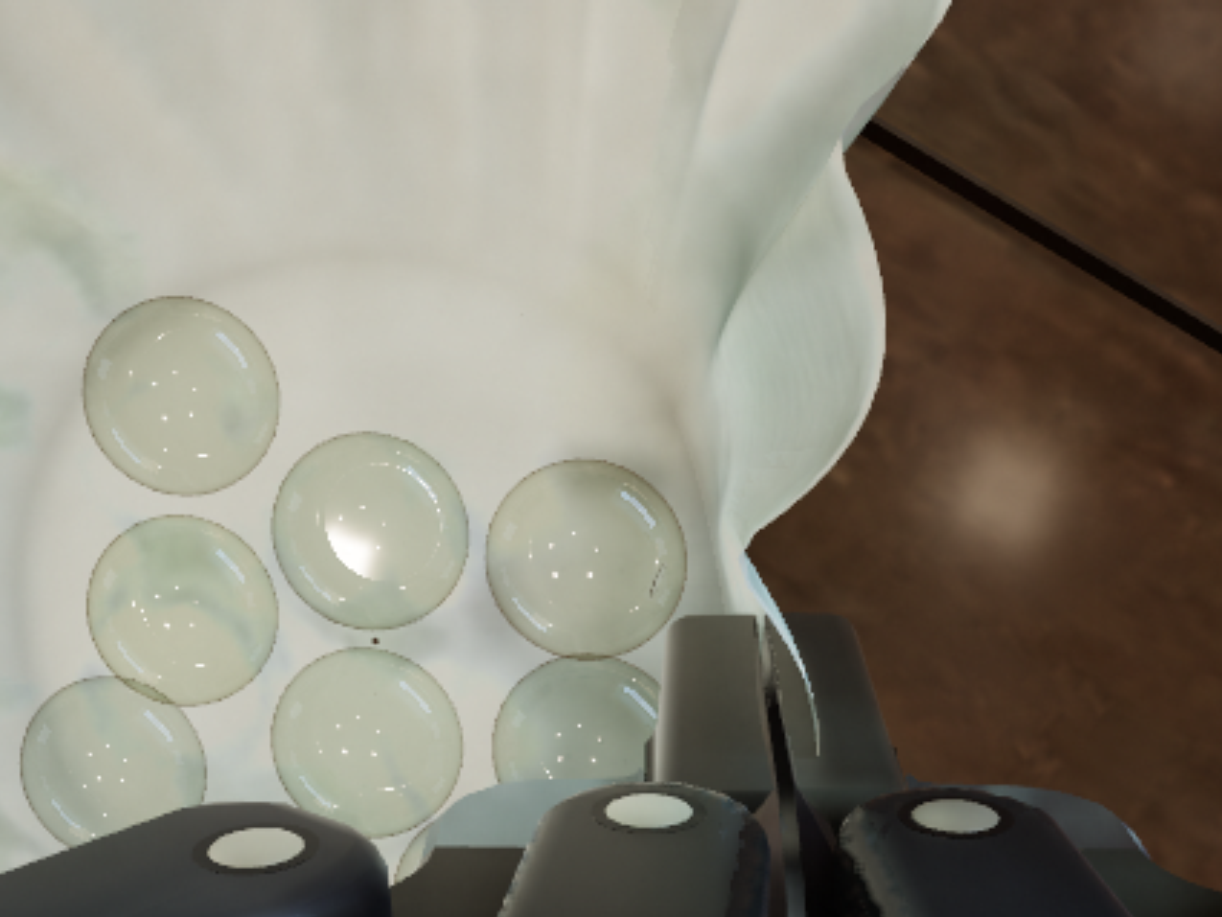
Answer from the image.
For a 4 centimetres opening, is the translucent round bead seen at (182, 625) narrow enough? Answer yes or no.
Yes.

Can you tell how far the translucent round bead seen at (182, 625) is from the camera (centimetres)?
17.4

